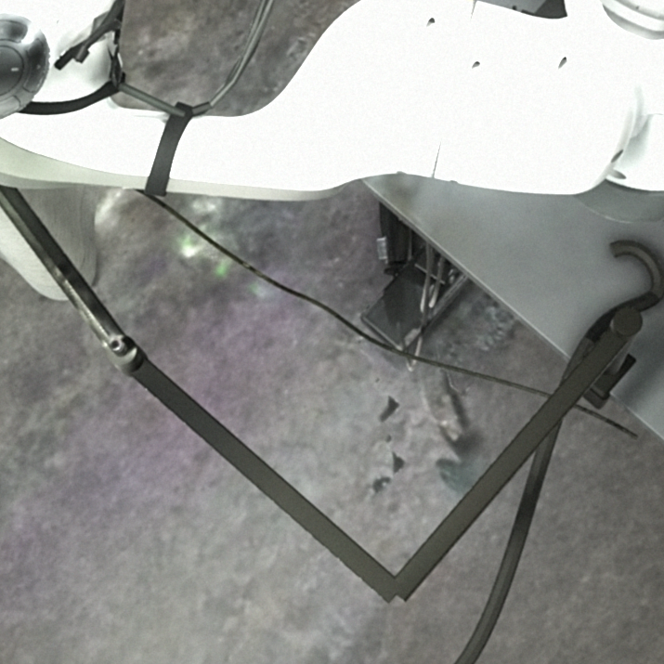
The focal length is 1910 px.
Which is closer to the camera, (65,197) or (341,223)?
(65,197)

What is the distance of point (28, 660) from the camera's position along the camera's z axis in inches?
104.33

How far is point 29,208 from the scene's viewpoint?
5.331 ft

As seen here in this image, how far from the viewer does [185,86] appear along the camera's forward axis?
2.801 m

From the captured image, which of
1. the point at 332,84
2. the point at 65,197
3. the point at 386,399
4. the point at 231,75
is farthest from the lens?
the point at 386,399

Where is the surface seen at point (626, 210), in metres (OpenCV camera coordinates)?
(0.192, -0.079, 1.240)

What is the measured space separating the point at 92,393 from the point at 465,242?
3.399ft

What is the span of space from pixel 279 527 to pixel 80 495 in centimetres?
28.3

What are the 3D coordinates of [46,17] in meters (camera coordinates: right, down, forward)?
(-0.163, -0.180, 1.096)

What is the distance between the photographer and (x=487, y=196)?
71.54 inches

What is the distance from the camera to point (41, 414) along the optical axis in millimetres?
2716

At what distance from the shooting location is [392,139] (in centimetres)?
113.4

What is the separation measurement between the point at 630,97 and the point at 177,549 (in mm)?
1642

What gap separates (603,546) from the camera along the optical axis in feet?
8.682

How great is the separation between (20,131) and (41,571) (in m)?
1.578

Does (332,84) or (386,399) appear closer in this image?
(332,84)

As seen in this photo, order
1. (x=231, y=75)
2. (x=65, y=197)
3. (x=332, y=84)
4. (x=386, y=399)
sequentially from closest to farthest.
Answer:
1. (x=332, y=84)
2. (x=231, y=75)
3. (x=65, y=197)
4. (x=386, y=399)

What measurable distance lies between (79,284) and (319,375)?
112.2cm

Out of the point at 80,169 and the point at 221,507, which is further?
the point at 221,507

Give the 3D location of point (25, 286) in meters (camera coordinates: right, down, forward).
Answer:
(-0.439, -0.065, 2.753)

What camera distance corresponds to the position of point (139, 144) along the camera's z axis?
1196mm

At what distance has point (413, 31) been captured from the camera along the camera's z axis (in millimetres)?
1118

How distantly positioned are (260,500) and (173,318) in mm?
290
